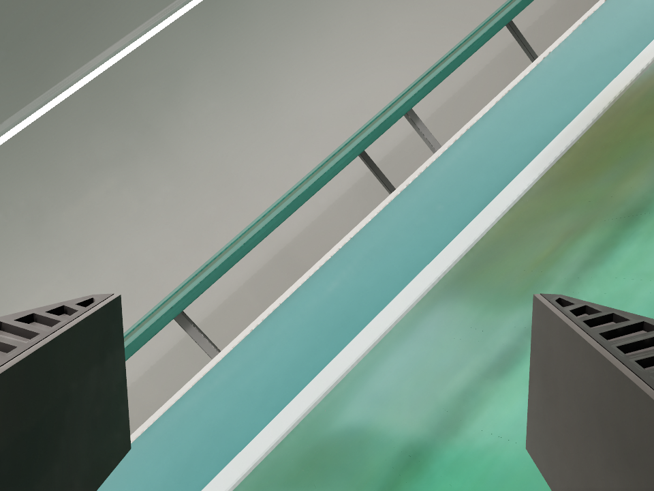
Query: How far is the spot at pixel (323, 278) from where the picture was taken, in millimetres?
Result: The camera is separated from the spot at pixel (323, 278) by 753 millimetres.
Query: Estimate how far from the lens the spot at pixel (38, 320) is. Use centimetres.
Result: The range from the camera to the spot at pixel (38, 320) is 8.8 centimetres.
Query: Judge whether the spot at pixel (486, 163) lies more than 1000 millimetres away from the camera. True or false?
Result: false
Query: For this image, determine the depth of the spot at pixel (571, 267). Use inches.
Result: From where the picture was taken, the spot at pixel (571, 267) is about 12.5 inches away.
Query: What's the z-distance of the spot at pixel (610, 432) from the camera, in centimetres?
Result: From the lens, the spot at pixel (610, 432) is about 6.7 centimetres away.
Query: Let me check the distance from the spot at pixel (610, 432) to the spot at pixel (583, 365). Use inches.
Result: The segment joining the spot at pixel (610, 432) and the spot at pixel (583, 365) has a length of 0.4 inches.
